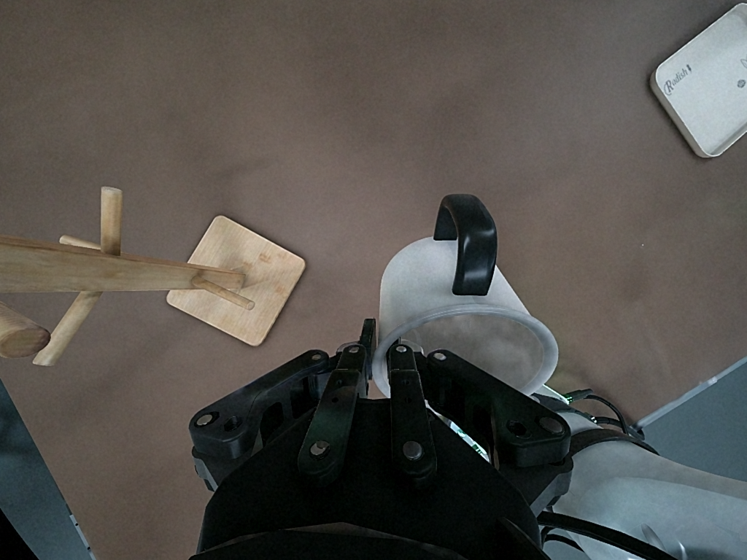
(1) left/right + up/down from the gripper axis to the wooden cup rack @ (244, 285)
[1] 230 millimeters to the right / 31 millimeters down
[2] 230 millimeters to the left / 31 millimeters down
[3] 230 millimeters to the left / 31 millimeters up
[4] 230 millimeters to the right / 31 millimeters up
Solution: 2
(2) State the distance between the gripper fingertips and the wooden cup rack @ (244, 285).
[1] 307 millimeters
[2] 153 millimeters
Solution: 1
